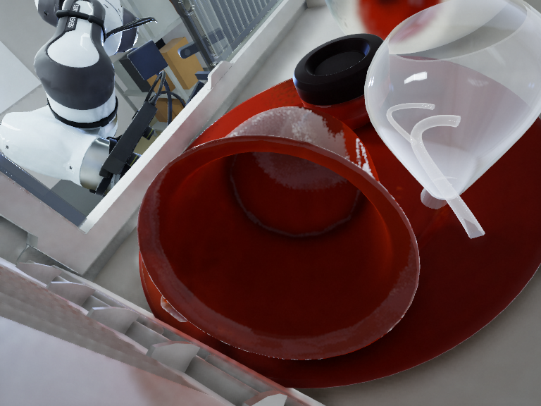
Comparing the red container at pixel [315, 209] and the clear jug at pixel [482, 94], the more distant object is the red container.
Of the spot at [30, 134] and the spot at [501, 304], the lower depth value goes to the spot at [501, 304].
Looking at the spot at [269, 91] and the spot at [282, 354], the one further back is the spot at [269, 91].
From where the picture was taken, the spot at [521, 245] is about 0.124 m away.
